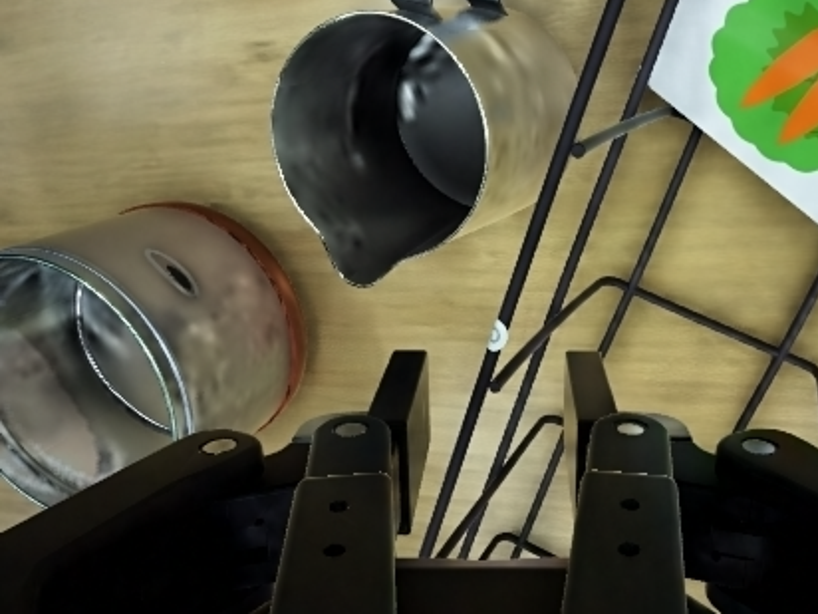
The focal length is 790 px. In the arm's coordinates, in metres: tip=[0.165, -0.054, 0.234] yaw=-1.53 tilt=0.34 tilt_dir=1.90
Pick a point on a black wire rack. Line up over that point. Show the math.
Black wire rack: at (614, 153)
Where the gripper would land: (622, 228)
Offset right in the picture ≈ 0.007 m
Offset up in the picture ≈ 0.037 m
Picture right, in the arm's axes = (cos(yaw), sin(yaw)) = (cos(-1.53), sin(-1.53)) = (0.041, -0.999)
Picture up, in the arm's axes = (-sin(yaw), cos(yaw)) = (0.999, 0.041)
Move = offset right · picture right + offset up · picture up = 0.007 · (0.041, -0.999) + 0.037 · (0.999, 0.041) = (0.037, -0.005) m
Goal = tip + move = (0.165, -0.054) + (0.037, -0.005) = (0.202, -0.059) m
Length of the move = √(0.037² + (-0.005)²) = 0.037 m
Lined up to begin with (within 0.02 m)? 0.037 ≥ 0.02, so no
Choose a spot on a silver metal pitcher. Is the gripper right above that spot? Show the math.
Silver metal pitcher: at (471, 102)
Where the gripper would land: (622, 228)
Offset right in the picture ≈ -0.058 m
Offset up in the picture ≈ 0.043 m
Picture right, in the arm's axes = (cos(yaw), sin(yaw)) = (cos(-1.53), sin(-1.53)) = (0.041, -0.999)
Picture up, in the arm's axes = (-sin(yaw), cos(yaw)) = (0.999, 0.041)
Move = offset right · picture right + offset up · picture up = -0.058 · (0.041, -0.999) + 0.043 · (0.999, 0.041) = (0.041, 0.060) m
Goal = tip + move = (0.165, -0.054) + (0.041, 0.060) = (0.206, 0.006) m
Length of the move = √(0.041² + 0.060²) = 0.073 m
Lined up (within 0.02 m)? 0.073 ≥ 0.02, so no
